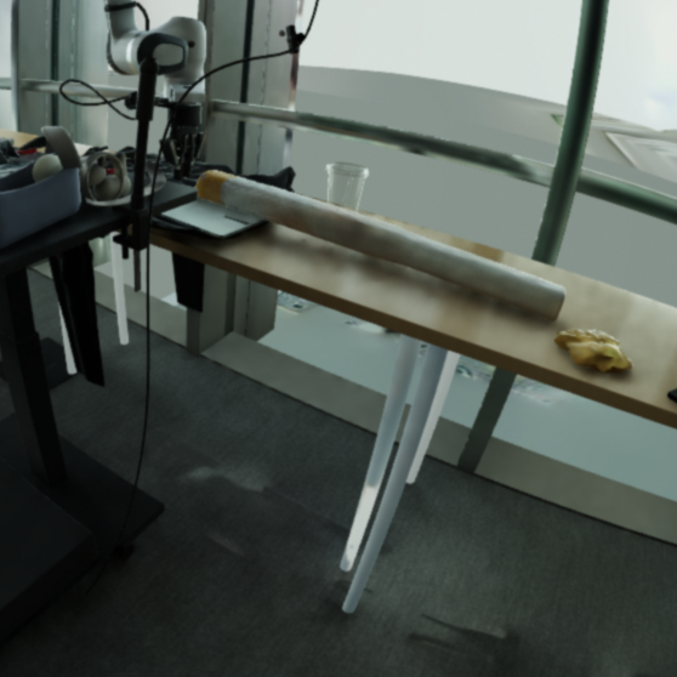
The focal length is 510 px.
Check which of pixel (46, 222) and pixel (62, 368) is farther from the camera.
pixel (62, 368)
Give me the depth of pixel (81, 631).
2.8 feet
pixel (663, 379) vs pixel (152, 380), which is further away
pixel (152, 380)
What's the camera depth reading for pixel (590, 477)?
4.9 feet
